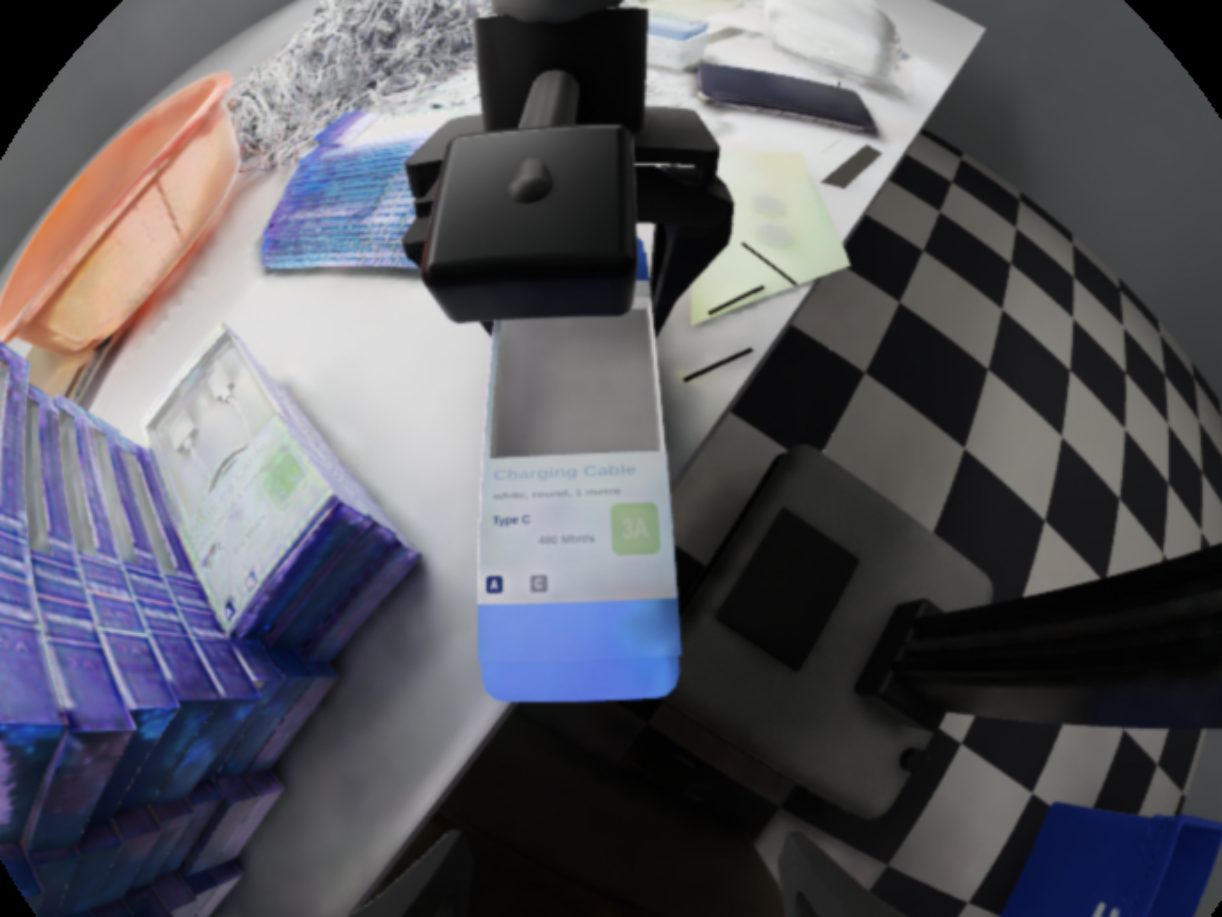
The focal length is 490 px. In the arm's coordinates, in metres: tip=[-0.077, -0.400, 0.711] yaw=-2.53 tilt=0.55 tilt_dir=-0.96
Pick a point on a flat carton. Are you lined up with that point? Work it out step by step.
Flat carton: at (407, 127)
Where the gripper would land: (625, 676)
Offset right in the image ≈ -0.165 m
Offset up in the image ≈ 0.410 m
Image right, in the arm's axes = (cos(yaw), sin(yaw)) = (cos(-2.53), sin(-2.53)) = (-0.819, -0.574)
Image up, in the arm's axes = (-sin(yaw), cos(yaw)) = (0.574, -0.819)
Move = offset right × image right + offset up × image up = -0.165 × (-0.819, -0.574) + 0.410 × (0.574, -0.819) = (0.370, -0.241) m
Target = tip + move = (-0.077, -0.400) + (0.370, -0.241) = (0.293, -0.641) m
Distance to move = √(0.370² + (-0.241)²) = 0.442 m
Lined up (within 0.02 m)? 0.442 ≥ 0.02, so no
